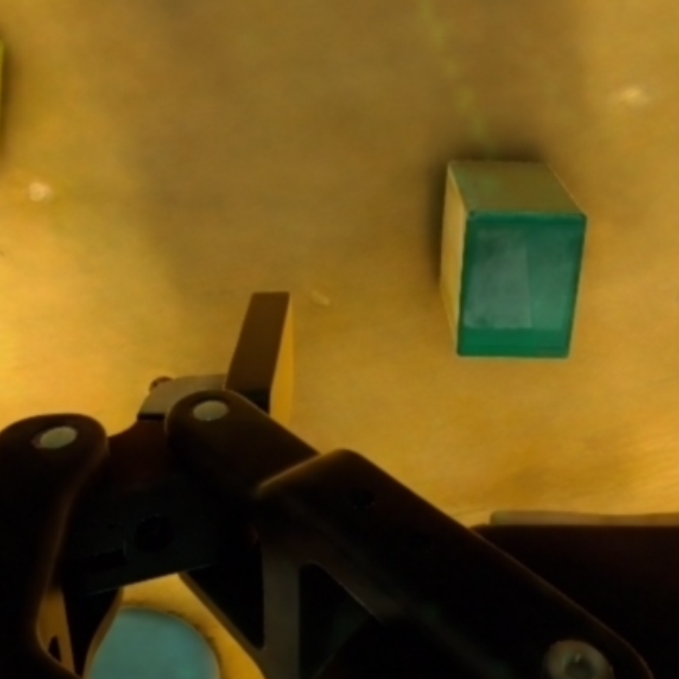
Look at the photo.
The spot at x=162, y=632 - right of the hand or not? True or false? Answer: false
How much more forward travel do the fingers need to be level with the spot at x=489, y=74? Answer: around 6.1 centimeters
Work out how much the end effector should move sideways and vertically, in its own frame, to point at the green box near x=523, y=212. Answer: right by 0.8 centimeters; up by 1.3 centimeters
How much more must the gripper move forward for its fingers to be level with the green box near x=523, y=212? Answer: around 2.0 centimeters
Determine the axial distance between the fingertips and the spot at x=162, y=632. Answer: around 4.9 centimeters
